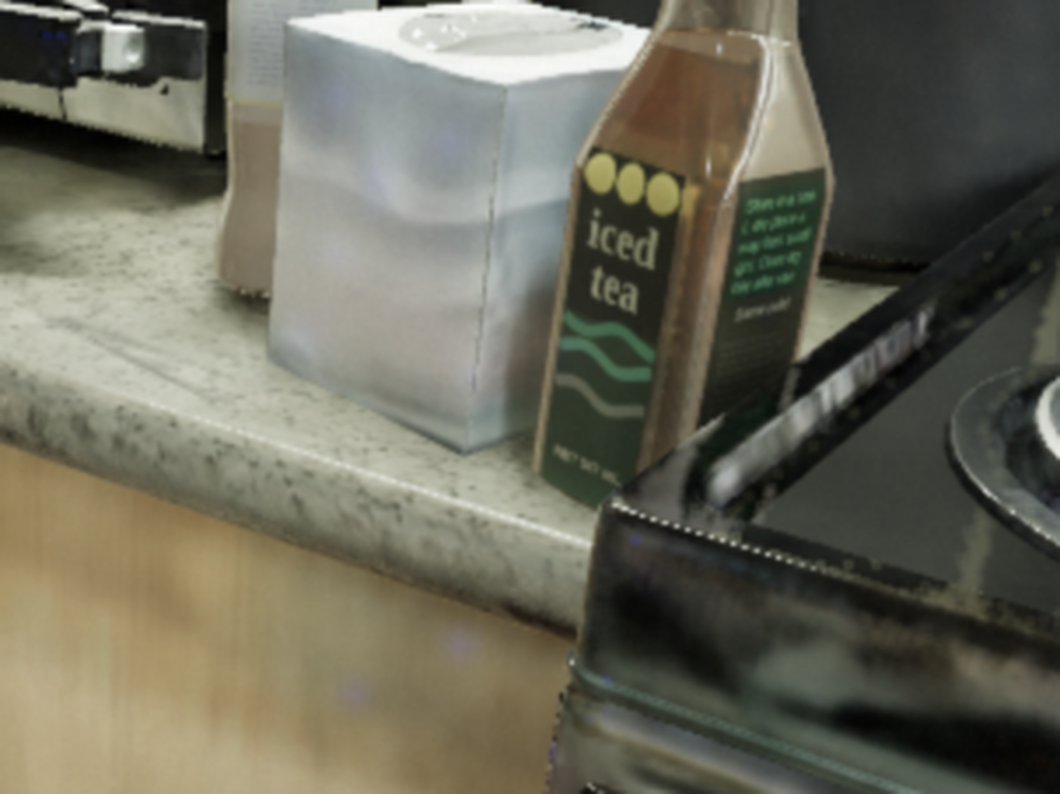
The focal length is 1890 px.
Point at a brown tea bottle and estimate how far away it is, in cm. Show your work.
Location: (743, 215)
Opposite edges: (570, 180), (828, 216)
Size in pixels = √((828 − 570)² + (216 − 180)²) = 260 px
True size ≈ 8.1 cm
Depth = focal length × true size ÷ size in pixels = 1890 × 8.1 ÷ 260 = 58.9 cm
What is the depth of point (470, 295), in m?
0.648
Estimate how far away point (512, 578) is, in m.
0.627
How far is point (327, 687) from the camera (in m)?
0.737
